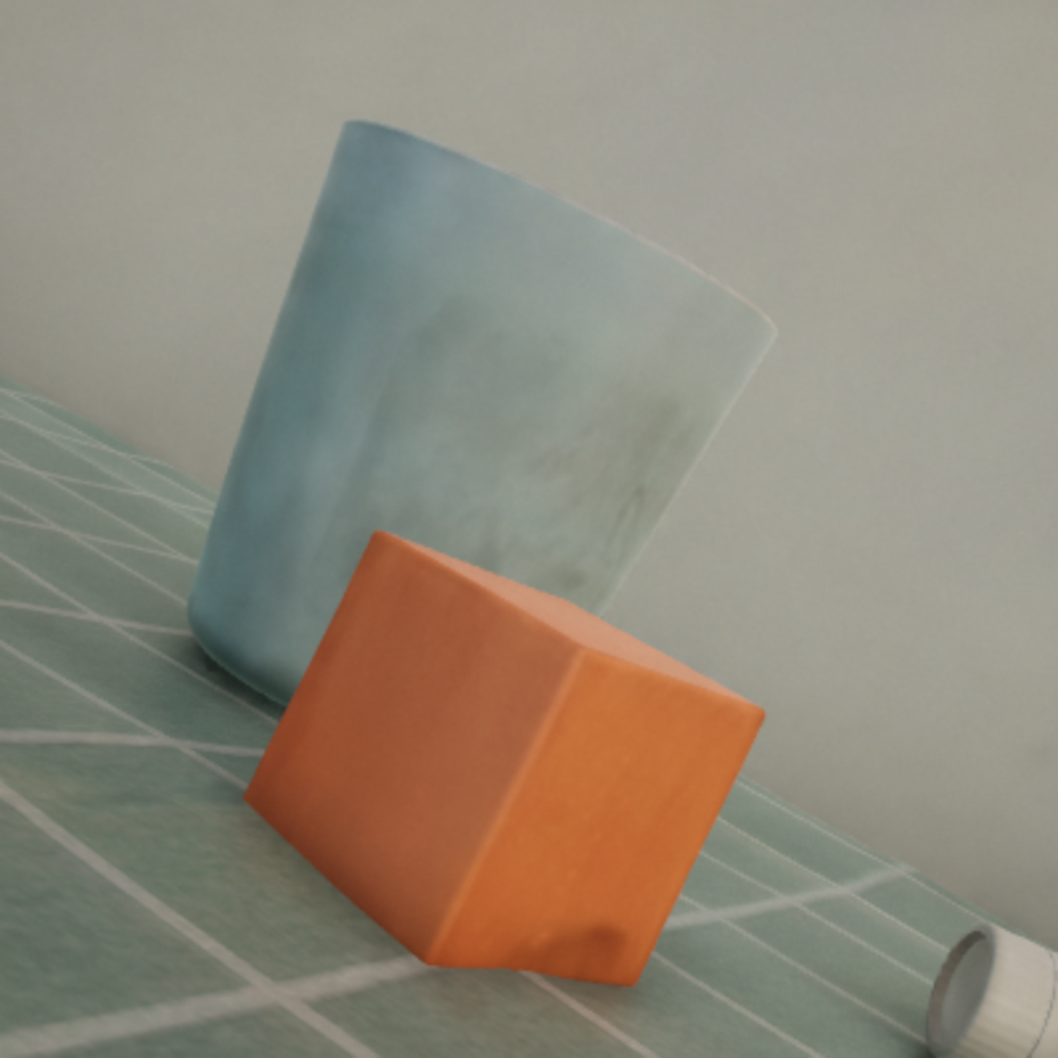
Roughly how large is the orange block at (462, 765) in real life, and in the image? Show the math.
Real span ~ 4.8 cm
Endpoints: (299, 685), (687, 876)
Span in pixels = sqrt((687 - 299)**2 + (876 - 685)**2) = 432 px
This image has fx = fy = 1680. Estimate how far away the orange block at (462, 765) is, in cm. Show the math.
Depth = focal length * real span / span in pixels = 1680 * 4.8 / 432 = 18.7 cm
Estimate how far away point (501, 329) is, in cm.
23.2
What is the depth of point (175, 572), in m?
0.320
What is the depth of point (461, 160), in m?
0.231
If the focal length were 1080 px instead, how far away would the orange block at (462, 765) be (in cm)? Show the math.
Depth = focal length * real span / span in pixels = 1080 * 4.8 / 432 = 12.0 cm
